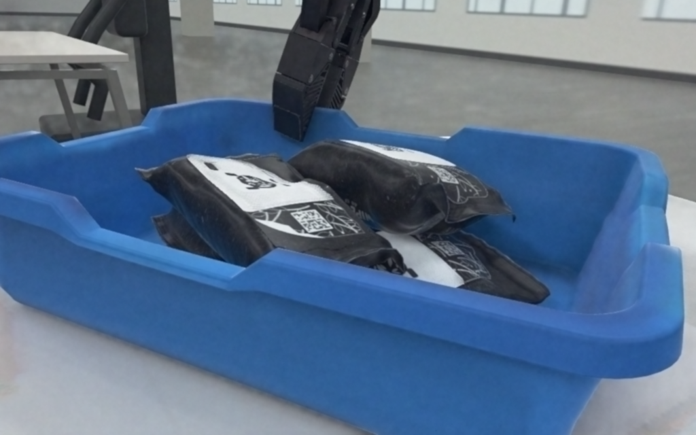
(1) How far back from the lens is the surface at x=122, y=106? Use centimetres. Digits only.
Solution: 161.9
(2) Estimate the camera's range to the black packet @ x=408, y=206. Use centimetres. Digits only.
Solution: 26.7
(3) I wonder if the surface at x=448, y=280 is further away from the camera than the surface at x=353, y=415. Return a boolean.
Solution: true
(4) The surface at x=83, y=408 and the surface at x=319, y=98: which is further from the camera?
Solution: surface at x=319, y=98
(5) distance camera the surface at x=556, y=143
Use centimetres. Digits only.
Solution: 33.5
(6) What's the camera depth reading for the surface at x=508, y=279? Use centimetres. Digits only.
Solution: 29.4
